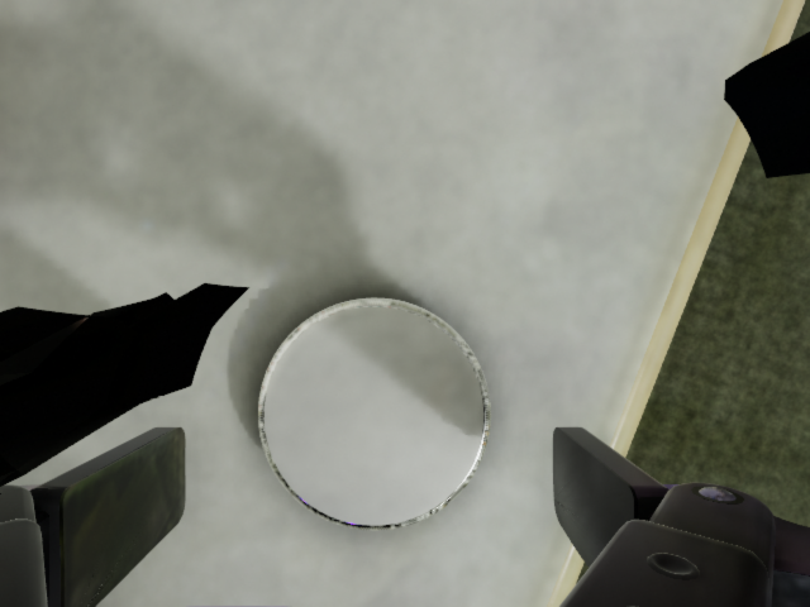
Query: you're the gripper. is point x=196, y=596 less than 15 centimetres from your fingertips? (yes/no)
Result: Yes
Query: In which direction and by how much should the end effector translate sideways to align with point x=505, y=412, in centimetres? Roughly is fine. Write numbers in words.
Result: Four centimetres to the right
Query: Compute the lateral displacement of point x=530, y=488 from the center of the fingertips. In centimetres, please. Roughly is fine. Write numbers in words.
Result: Five centimetres to the right
Query: Could you estimate how far point x=505, y=412 is from the camera, in centimetres? Roughly is fine. Write numbers in words.
Result: Thirteen centimetres
